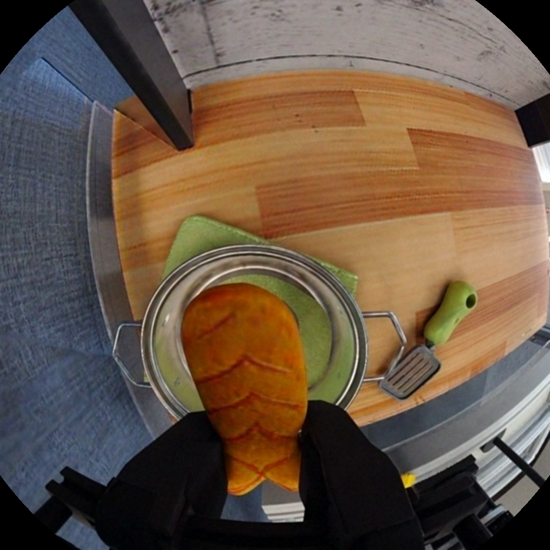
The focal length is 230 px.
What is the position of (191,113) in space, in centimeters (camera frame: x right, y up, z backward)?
(-5.2, 10.0, -11.5)

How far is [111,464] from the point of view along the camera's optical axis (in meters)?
0.111

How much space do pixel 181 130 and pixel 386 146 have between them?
0.119 meters

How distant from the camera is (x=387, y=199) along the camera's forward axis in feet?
0.403

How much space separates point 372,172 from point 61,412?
0.253m

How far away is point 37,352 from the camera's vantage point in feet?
0.288

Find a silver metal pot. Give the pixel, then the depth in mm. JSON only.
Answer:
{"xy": [348, 373], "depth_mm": 100}

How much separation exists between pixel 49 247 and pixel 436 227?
0.269 metres

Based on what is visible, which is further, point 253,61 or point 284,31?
point 253,61

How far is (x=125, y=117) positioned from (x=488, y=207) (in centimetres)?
27.6

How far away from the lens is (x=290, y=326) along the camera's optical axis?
53 millimetres

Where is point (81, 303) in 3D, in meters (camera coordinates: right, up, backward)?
(-0.156, -0.023, -0.143)

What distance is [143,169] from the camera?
118mm

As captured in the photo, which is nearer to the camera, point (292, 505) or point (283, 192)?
point (283, 192)

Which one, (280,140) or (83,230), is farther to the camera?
(83,230)

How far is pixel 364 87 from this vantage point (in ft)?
0.374

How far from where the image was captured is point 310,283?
0.117m

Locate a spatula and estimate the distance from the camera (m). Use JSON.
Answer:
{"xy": [449, 317], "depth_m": 0.115}

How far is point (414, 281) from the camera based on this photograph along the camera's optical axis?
0.128 metres
